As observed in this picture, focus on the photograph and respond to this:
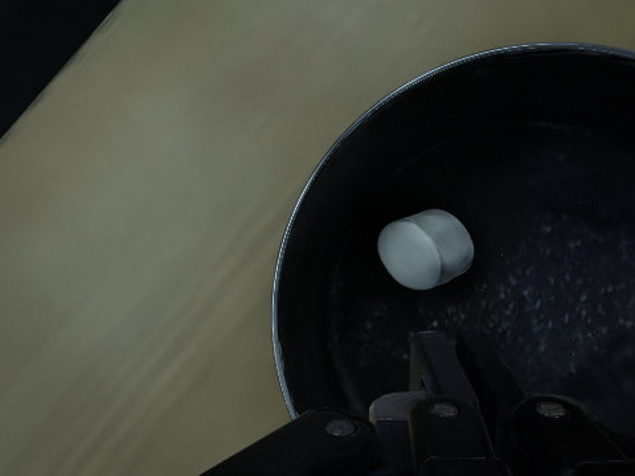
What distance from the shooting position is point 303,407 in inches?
9.17

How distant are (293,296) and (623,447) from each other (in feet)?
0.459

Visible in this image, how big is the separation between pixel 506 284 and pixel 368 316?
56 millimetres

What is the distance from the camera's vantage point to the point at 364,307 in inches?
11.70

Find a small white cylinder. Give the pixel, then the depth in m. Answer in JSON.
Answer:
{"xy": [443, 239], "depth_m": 0.264}

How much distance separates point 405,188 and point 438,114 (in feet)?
0.136

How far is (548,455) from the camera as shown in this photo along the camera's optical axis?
0.356 feet

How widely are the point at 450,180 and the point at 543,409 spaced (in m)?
0.183

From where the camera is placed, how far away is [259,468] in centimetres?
10.3

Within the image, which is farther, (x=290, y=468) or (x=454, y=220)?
(x=454, y=220)

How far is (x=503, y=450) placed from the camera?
0.427 feet

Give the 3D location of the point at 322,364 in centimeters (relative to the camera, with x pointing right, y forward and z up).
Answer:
(0.2, 28.2, -4.9)

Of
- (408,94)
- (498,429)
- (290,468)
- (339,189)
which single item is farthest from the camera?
(339,189)

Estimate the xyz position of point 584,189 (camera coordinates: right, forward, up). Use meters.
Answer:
(0.105, 0.286, 0.019)

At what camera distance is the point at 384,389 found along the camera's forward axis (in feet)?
0.959

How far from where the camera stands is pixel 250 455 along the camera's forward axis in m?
0.106

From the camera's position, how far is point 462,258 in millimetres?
272

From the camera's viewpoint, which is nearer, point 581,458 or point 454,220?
point 581,458
